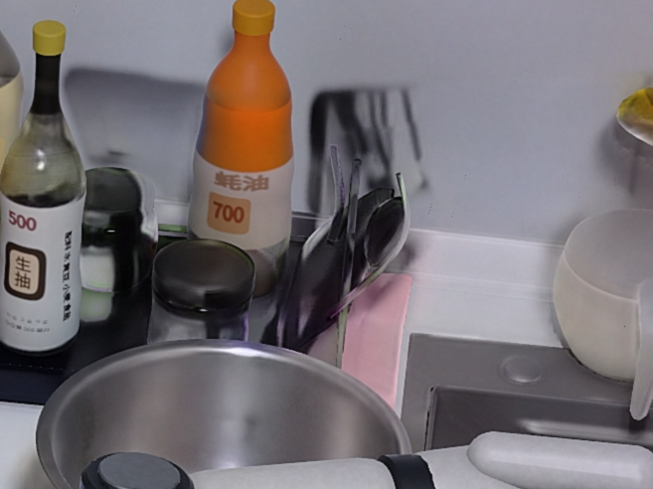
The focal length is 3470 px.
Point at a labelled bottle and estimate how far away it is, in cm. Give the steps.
Position in the image: (24, 328)
Edge pixels: (0, 202), (84, 206)
Size in pixels = √((84 - 0)² + (206 - 202)²) = 84 px
Real size ≈ 6.2 cm
Depth = focal length · real size / size in pixels = 3470 · 6.2 / 84 = 256.1 cm
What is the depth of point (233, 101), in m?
2.60
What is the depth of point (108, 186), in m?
2.68
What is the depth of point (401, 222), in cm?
266.2
